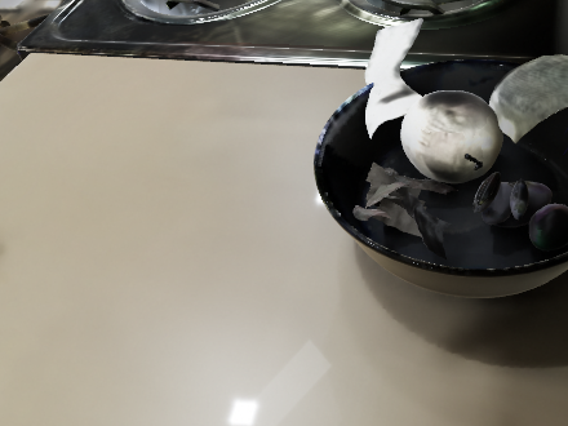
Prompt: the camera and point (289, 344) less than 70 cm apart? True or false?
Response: true

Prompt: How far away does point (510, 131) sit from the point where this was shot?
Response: 34.0 cm

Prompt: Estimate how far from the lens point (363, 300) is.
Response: 33.6 cm

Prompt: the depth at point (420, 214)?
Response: 32.0 cm

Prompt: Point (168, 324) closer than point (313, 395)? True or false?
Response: false

